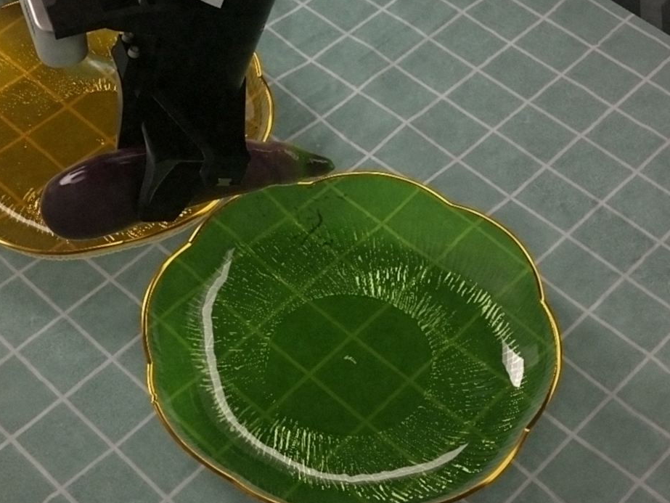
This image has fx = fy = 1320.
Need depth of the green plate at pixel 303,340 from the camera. 82.4 cm
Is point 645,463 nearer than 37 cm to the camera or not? No
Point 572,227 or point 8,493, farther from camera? Point 572,227
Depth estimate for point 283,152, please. 74.8 cm
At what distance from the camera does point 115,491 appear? 76.1 cm
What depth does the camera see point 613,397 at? 80.8 cm
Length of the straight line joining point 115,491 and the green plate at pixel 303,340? 15.0 cm
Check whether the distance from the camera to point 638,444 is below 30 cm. No
